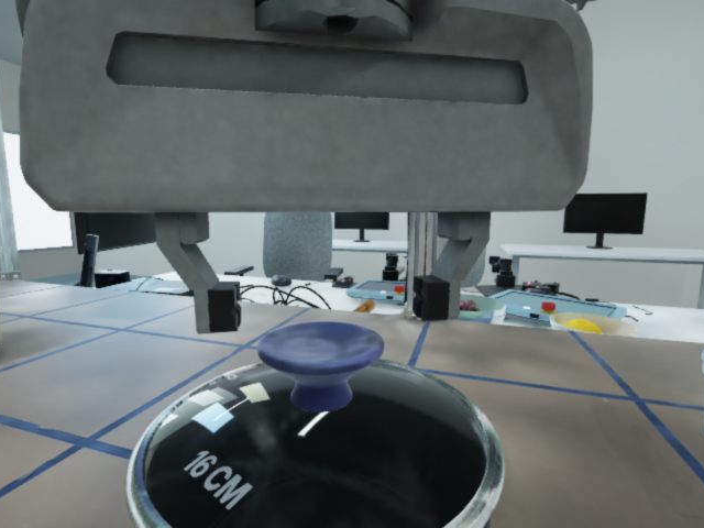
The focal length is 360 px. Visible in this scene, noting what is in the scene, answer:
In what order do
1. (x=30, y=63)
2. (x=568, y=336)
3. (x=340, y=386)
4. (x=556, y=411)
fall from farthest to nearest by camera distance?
1. (x=568, y=336)
2. (x=556, y=411)
3. (x=340, y=386)
4. (x=30, y=63)

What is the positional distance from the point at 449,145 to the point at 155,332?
60.7 centimetres

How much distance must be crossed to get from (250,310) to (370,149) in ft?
2.152

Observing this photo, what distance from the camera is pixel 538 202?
0.467 ft

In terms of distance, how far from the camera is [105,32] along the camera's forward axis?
109 mm

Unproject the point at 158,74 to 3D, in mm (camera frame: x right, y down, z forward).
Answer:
(-62, -61, 115)

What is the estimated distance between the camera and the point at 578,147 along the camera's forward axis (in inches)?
5.45

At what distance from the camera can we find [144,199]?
117 millimetres

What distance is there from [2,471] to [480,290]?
1.268 meters

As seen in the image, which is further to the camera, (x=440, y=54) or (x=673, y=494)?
(x=673, y=494)

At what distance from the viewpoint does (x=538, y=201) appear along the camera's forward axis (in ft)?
0.466

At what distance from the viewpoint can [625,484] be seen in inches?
10.60

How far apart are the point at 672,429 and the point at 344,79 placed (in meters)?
0.427

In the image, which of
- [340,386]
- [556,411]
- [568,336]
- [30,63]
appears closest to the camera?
[30,63]

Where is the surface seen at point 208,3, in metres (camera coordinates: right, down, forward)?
(-0.045, -0.082, 0.113)

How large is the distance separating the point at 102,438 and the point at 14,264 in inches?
41.87

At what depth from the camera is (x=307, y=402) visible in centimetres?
16.9

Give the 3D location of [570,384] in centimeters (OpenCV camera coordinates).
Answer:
(25.5, 14.1, 42.6)

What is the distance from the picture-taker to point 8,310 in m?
0.717

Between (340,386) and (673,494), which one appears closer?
(340,386)

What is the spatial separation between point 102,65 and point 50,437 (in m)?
0.352

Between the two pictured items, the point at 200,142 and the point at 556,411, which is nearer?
the point at 200,142

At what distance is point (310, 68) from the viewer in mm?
123
